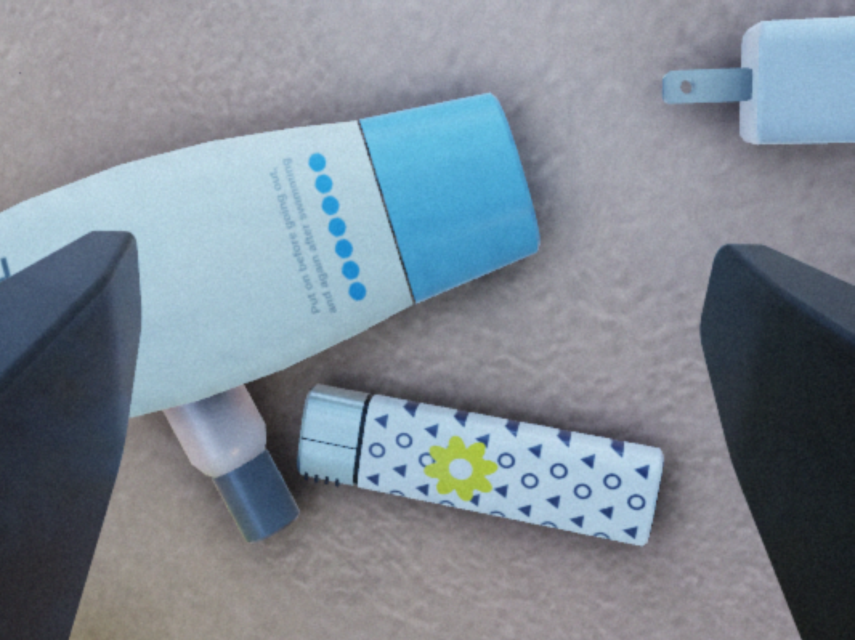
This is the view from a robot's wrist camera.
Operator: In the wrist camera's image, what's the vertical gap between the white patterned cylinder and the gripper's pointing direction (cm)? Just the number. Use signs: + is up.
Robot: -11.3
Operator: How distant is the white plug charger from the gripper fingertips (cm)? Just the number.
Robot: 13.5
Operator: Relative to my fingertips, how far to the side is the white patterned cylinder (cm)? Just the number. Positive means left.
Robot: -3.3
